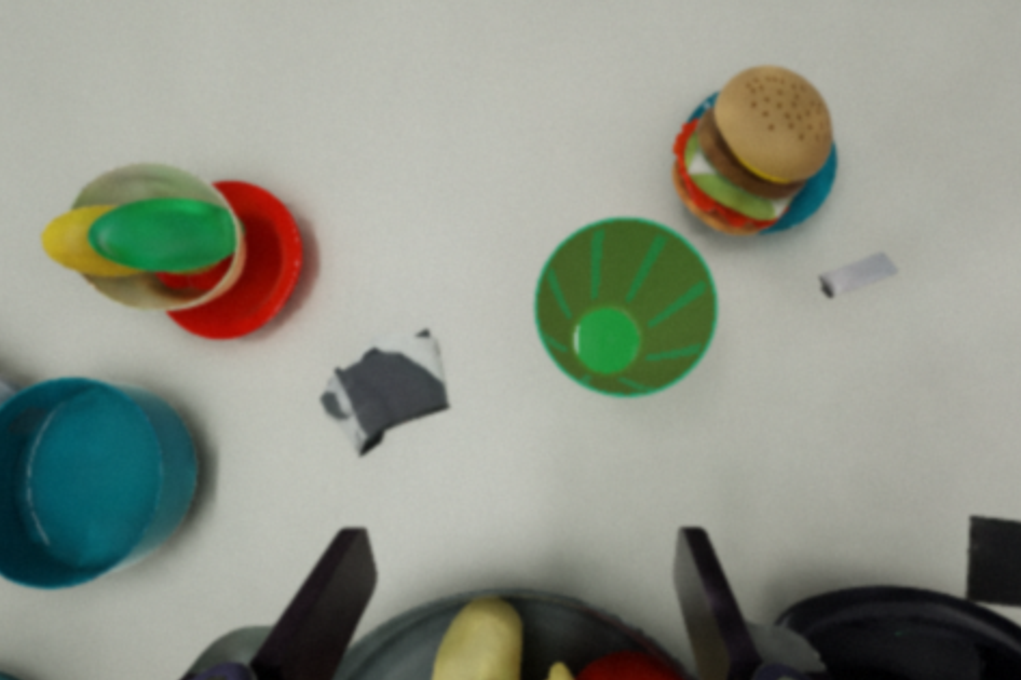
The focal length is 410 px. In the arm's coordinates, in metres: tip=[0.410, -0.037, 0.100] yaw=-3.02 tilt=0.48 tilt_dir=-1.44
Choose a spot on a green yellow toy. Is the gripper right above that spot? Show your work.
Green yellow toy: at (182, 240)
Where the gripper would land: (544, 471)
Offset right in the image ≈ -0.190 m
Offset up in the image ≈ 0.125 m
Image right, in the arm's axes = (cos(yaw), sin(yaw)) = (cos(-3.02), sin(-3.02)) = (-0.993, -0.121)
Image up, in the arm's axes = (-sin(yaw), cos(yaw)) = (0.121, -0.993)
Move = offset right × image right + offset up × image up = -0.190 × (-0.993, -0.121) + 0.125 × (0.121, -0.993) = (0.204, -0.101) m
Target = tip + move = (0.410, -0.037) + (0.204, -0.101) = (0.614, -0.138) m
Length of the move = √(0.204² + (-0.101)²) = 0.228 m
Lined up (within 0.02 m)? 0.228 ≥ 0.02, so no
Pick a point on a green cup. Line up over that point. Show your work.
Green cup: at (650, 281)
Where the gripper would land: (544, 471)
Offset right in the image ≈ 0.057 m
Offset up in the image ≈ 0.105 m
Image right, in the arm's axes = (cos(yaw), sin(yaw)) = (cos(-3.02), sin(-3.02)) = (-0.993, -0.121)
Image up, in the arm's axes = (-sin(yaw), cos(yaw)) = (0.121, -0.993)
Move = offset right × image right + offset up × image up = 0.057 × (-0.993, -0.121) + 0.105 × (0.121, -0.993) = (-0.044, -0.111) m
Target = tip + move = (0.410, -0.037) + (-0.044, -0.111) = (0.366, -0.148) m
Length of the move = √((-0.044)² + (-0.111)²) = 0.119 m
Lined up before the move (within 0.02 m)? 0.119 ≥ 0.02, so no
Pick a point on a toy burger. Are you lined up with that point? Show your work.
Toy burger: at (734, 175)
Where the gripper would land: (544, 471)
Offset right in the image ≈ 0.098 m
Offset up in the image ≈ 0.156 m
Image right, in the arm's axes = (cos(yaw), sin(yaw)) = (cos(-3.02), sin(-3.02)) = (-0.993, -0.121)
Image up, in the arm's axes = (-sin(yaw), cos(yaw)) = (0.121, -0.993)
Move = offset right × image right + offset up × image up = 0.098 × (-0.993, -0.121) + 0.156 × (0.121, -0.993) = (-0.078, -0.167) m
Target = tip + move = (0.410, -0.037) + (-0.078, -0.167) = (0.332, -0.204) m
Length of the move = √((-0.078)² + (-0.167)²) = 0.184 m
Lined up (within 0.02 m)? 0.184 ≥ 0.02, so no
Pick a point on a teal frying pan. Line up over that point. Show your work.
Teal frying pan: at (61, 497)
Where the gripper would land: (544, 471)
Offset right in the image ≈ -0.291 m
Offset up in the image ≈ -0.016 m
Image right, in the arm's axes = (cos(yaw), sin(yaw)) = (cos(-3.02), sin(-3.02)) = (-0.993, -0.121)
Image up, in the arm's axes = (-sin(yaw), cos(yaw)) = (0.121, -0.993)
Move = offset right × image right + offset up × image up = -0.291 × (-0.993, -0.121) + (-0.016) × (0.121, -0.993) = (0.287, 0.051) m
Target = tip + move = (0.410, -0.037) + (0.287, 0.051) = (0.697, 0.014) m
Length of the move = √(0.287² + 0.051²) = 0.291 m
Lined up before the move (within 0.02 m)? 0.291 ≥ 0.02, so no
